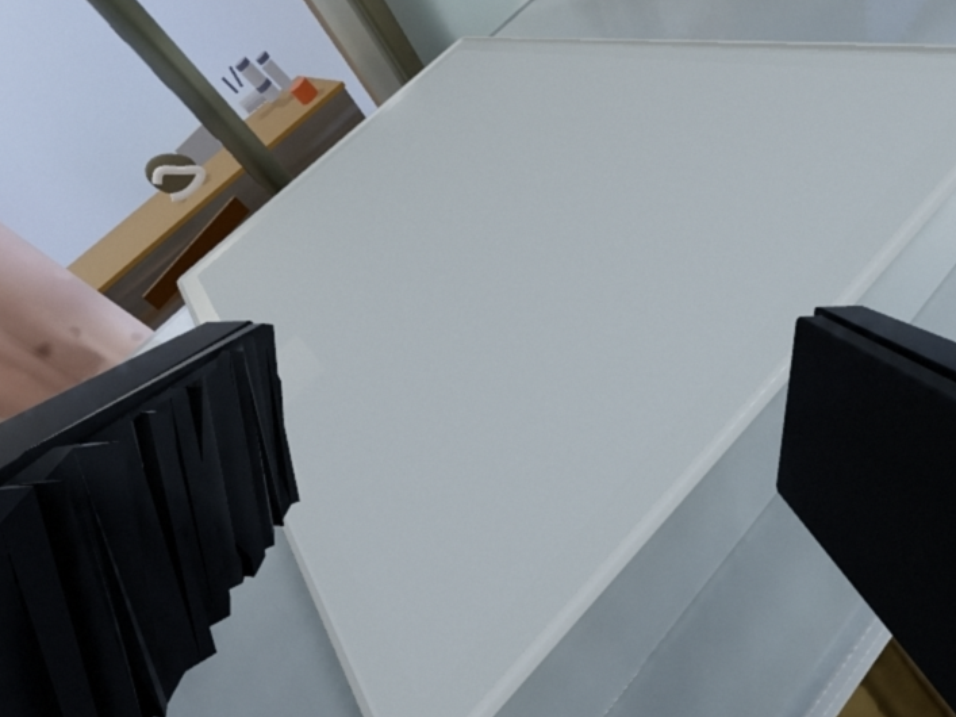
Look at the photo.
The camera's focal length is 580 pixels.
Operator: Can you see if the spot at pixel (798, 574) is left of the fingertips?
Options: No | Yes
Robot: No
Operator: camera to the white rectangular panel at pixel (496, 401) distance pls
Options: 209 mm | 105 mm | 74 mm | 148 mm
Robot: 209 mm
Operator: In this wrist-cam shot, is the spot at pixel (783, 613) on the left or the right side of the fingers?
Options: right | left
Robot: right
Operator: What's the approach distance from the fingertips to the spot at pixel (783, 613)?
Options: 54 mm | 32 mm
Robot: 32 mm
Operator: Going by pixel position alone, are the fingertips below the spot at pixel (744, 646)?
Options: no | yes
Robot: no
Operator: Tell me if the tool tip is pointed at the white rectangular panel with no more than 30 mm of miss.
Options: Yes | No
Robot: No
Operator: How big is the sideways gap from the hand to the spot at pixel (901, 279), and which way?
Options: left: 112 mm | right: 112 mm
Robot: right: 112 mm
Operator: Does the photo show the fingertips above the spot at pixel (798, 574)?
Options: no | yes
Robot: yes
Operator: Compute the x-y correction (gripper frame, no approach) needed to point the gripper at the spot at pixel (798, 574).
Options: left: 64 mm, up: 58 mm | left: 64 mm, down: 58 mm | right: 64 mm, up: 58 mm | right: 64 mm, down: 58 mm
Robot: right: 64 mm, down: 58 mm
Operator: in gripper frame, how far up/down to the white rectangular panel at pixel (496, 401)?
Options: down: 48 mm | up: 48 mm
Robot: down: 48 mm
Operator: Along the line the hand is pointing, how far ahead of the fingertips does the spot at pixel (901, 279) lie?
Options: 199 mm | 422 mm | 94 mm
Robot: 94 mm
